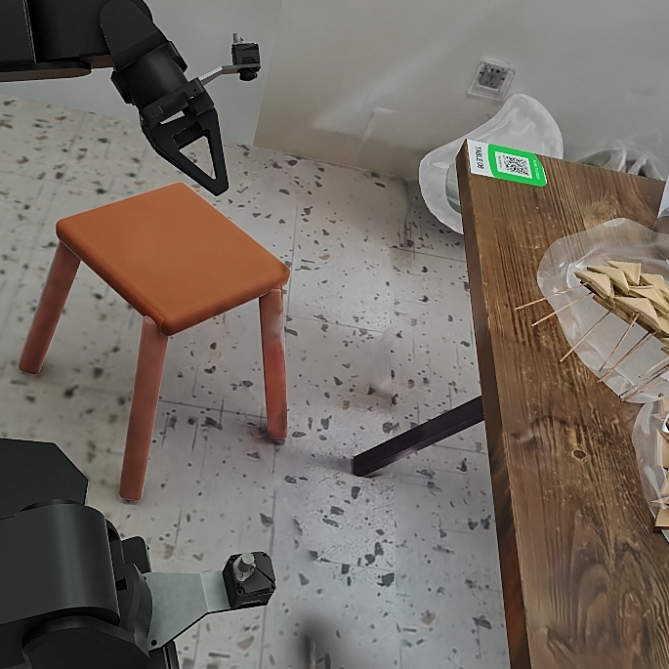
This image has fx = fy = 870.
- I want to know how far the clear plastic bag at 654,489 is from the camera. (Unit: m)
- Approximately 0.96m
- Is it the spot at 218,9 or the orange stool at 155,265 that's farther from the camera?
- The spot at 218,9
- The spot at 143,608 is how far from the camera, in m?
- Approximately 0.49m
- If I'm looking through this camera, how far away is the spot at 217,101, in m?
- Approximately 2.29m
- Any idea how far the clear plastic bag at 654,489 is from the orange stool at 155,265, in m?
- Approximately 0.83m
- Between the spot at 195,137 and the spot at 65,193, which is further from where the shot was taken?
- The spot at 65,193
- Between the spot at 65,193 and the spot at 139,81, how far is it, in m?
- Approximately 1.37m
